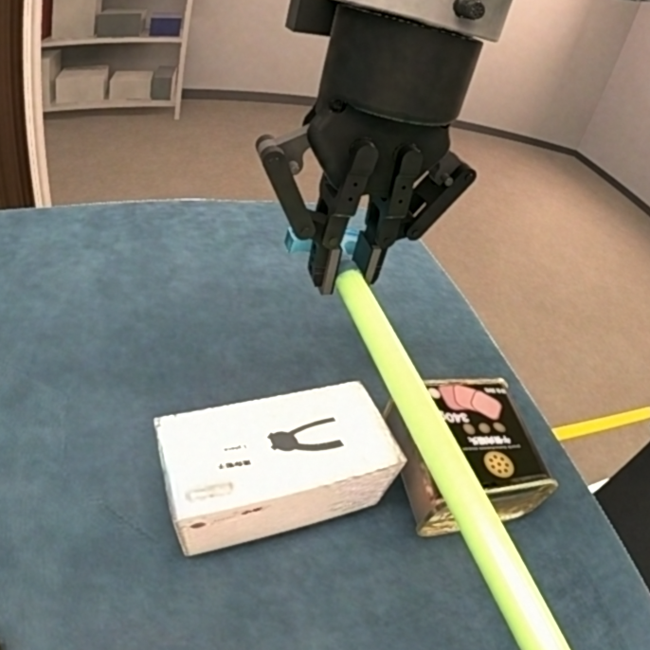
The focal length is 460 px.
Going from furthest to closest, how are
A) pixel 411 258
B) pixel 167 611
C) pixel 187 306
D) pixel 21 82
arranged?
pixel 21 82 → pixel 411 258 → pixel 187 306 → pixel 167 611

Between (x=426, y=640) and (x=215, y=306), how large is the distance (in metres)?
0.303

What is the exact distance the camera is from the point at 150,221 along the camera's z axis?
473 millimetres

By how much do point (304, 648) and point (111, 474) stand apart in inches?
6.15

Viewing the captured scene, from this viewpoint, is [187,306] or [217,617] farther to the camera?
[187,306]

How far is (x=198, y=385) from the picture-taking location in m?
0.329

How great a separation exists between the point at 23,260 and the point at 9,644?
0.344 metres

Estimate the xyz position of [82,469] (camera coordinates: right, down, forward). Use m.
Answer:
(-0.156, 0.090, 0.260)

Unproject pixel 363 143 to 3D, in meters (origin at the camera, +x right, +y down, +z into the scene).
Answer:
(0.018, -0.092, 0.222)

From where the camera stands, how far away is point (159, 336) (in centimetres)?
35.6

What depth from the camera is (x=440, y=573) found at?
25.3cm

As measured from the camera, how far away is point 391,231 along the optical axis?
0.895ft

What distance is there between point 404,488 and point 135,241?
346 mm

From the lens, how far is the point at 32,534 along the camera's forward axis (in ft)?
0.720

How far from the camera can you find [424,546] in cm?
26.6

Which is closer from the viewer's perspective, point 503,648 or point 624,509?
point 503,648

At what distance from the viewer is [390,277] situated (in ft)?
1.565

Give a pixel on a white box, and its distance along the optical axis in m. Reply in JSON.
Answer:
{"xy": [314, 432], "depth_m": 0.253}
